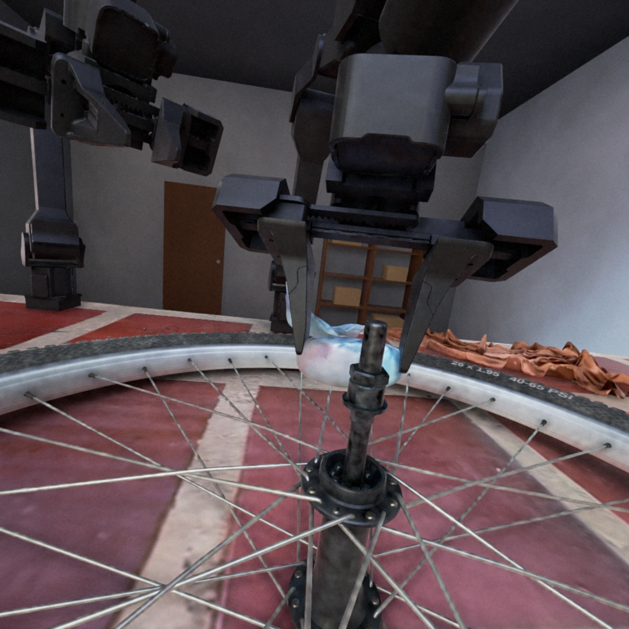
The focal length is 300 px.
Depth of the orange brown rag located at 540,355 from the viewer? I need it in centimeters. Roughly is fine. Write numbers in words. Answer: Fifty-five centimetres.
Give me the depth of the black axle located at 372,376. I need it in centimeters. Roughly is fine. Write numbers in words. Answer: Eleven centimetres.
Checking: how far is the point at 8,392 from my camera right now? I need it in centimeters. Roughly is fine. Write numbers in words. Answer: Twenty-three centimetres.
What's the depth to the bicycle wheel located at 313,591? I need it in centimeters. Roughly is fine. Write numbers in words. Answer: Fourteen centimetres.
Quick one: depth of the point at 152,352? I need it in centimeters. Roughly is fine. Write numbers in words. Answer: Thirty-two centimetres.
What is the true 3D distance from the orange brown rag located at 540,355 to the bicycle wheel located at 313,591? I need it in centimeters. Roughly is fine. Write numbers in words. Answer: Fifty-eight centimetres.
